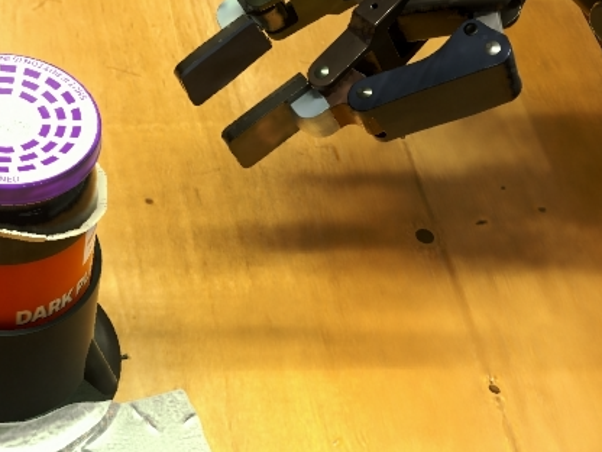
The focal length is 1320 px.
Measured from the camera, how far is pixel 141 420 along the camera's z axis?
53.5 cm

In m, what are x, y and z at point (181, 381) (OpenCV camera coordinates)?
(-0.050, 0.065, 0.553)

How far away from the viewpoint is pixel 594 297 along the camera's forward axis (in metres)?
0.64

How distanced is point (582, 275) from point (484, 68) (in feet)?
0.71

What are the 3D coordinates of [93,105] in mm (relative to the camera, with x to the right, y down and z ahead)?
(-72, -42, 455)

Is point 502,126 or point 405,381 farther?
point 502,126

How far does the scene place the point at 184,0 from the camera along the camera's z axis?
0.73 meters

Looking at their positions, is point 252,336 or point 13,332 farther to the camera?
point 252,336

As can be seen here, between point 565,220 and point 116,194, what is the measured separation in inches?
8.86

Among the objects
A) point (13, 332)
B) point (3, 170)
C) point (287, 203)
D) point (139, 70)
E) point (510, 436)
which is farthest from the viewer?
point (139, 70)

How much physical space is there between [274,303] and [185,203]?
0.226ft

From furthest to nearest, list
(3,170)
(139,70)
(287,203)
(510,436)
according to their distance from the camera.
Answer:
(139,70) → (287,203) → (510,436) → (3,170)

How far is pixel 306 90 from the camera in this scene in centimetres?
48.4

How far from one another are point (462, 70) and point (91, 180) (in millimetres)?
134

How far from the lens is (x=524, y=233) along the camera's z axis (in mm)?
658

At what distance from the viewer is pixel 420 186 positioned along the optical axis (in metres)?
0.67

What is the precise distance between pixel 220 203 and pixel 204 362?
0.10 m

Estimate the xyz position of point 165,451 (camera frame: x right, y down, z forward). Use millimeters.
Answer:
(-54, 90, 527)

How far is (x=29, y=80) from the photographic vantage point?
45.8 centimetres

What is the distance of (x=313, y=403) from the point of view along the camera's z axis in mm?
560

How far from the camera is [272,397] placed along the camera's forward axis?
1.828 ft

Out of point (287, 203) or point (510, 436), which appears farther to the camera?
point (287, 203)
